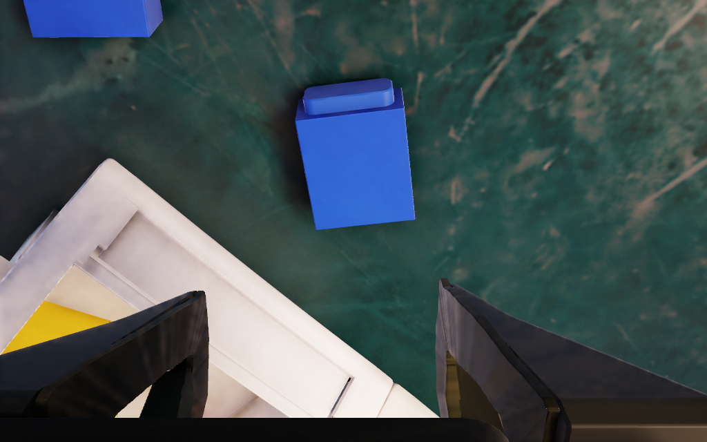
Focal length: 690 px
the spot at pixel 701,195 to the blue toy brick seen at 352,166 straight line (millimetres) = 119
distance from camera to the blue toy brick seen at 352,166 (millimetres) = 208
depth reading for the spot at pixel 507,190 (millimetres) = 230
d_depth(the spot at pixel 288,337, the spot at pixel 614,405) (millimetres) = 147
d(the spot at pixel 253,371, the spot at pixel 76,114) (millimetres) = 97
